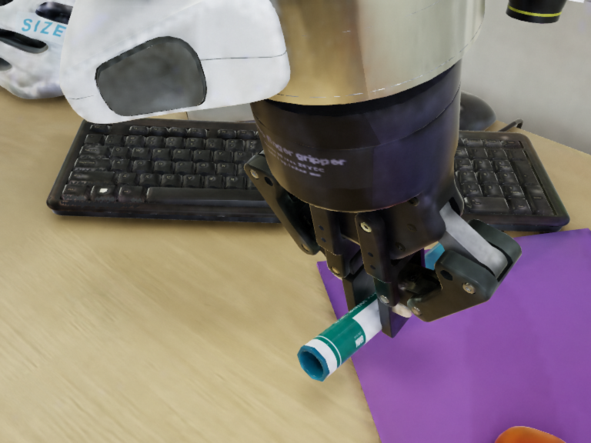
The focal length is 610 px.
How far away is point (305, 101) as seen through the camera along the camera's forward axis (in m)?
0.173

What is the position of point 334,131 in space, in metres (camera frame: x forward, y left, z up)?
(0.187, -0.012, 0.028)

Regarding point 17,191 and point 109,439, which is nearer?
point 109,439

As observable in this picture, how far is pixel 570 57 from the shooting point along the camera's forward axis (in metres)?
0.696

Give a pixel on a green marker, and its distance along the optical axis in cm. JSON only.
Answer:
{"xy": [355, 336], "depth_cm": 30.7}

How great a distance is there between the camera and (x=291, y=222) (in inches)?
11.90

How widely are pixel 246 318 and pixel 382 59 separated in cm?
30.1

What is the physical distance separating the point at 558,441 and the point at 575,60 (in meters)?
0.505

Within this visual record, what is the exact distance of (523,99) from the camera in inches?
29.70

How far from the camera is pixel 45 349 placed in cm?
40.2

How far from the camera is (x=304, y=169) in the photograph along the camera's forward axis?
0.207 metres

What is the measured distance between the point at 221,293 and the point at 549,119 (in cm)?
49.9

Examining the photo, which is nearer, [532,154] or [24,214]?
[24,214]

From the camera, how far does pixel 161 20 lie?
159 millimetres

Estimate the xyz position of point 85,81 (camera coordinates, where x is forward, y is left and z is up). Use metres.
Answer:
(0.171, 0.059, 0.039)

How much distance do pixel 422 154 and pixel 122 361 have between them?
0.274 metres

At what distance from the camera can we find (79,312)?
1.412 ft

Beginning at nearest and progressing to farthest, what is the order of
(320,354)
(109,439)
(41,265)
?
(320,354), (109,439), (41,265)
